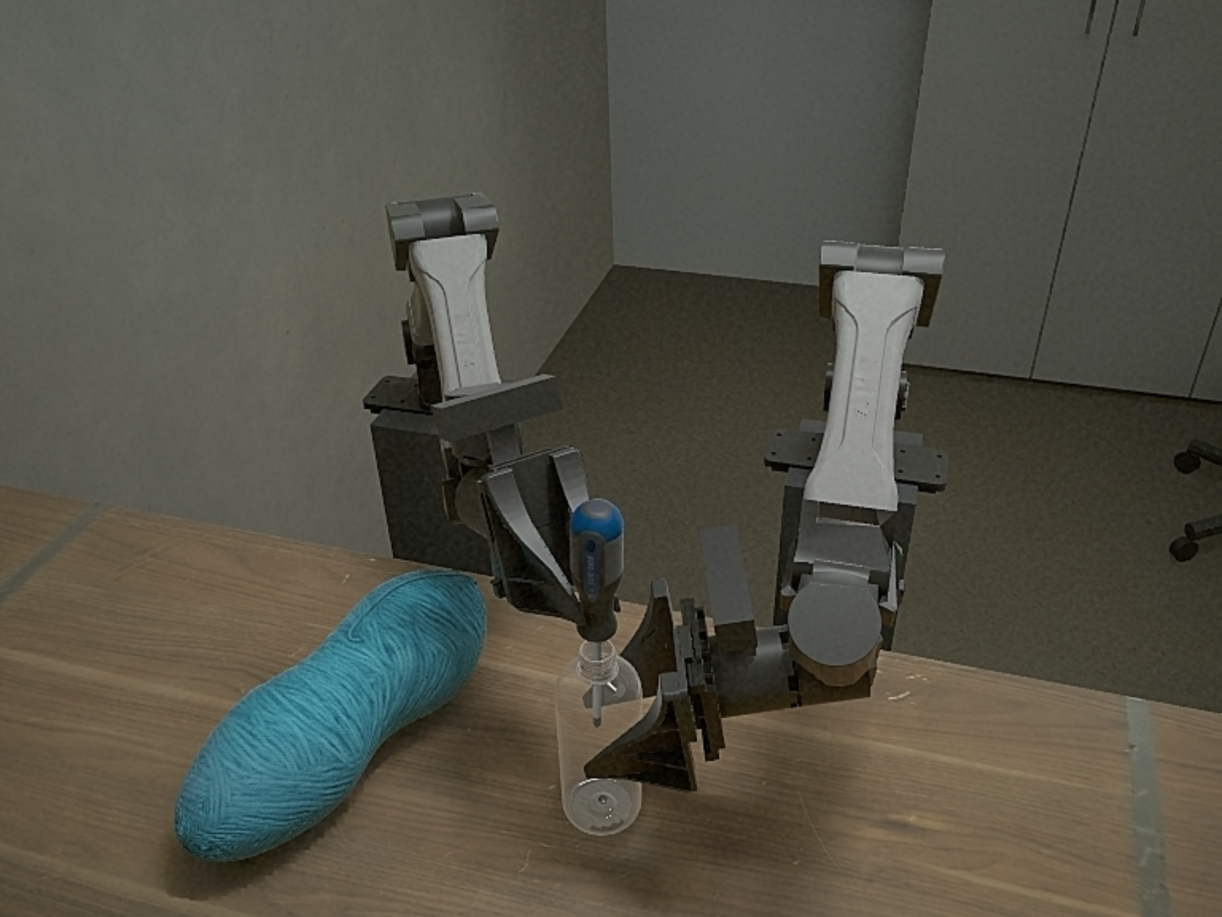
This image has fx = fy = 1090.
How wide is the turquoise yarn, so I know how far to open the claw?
About 95mm
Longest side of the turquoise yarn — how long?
About 305mm
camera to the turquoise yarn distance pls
About 773mm
